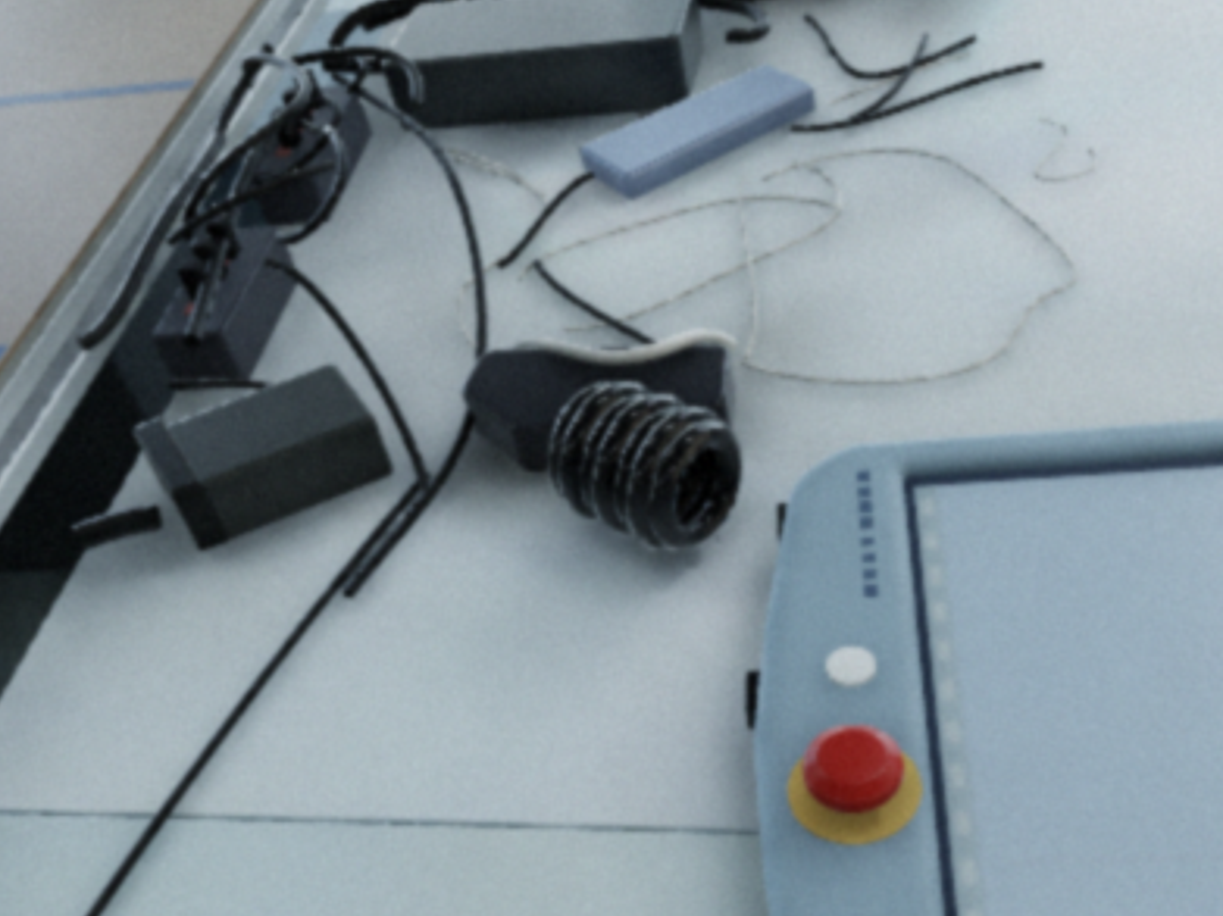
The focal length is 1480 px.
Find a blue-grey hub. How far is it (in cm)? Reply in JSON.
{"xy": [633, 157], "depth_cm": 81.4}
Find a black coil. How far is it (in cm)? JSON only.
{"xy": [664, 470], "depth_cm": 57.3}
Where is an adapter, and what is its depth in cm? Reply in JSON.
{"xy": [311, 414], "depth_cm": 66.1}
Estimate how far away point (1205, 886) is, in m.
0.445
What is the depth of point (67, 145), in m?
0.780
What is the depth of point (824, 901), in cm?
45.0
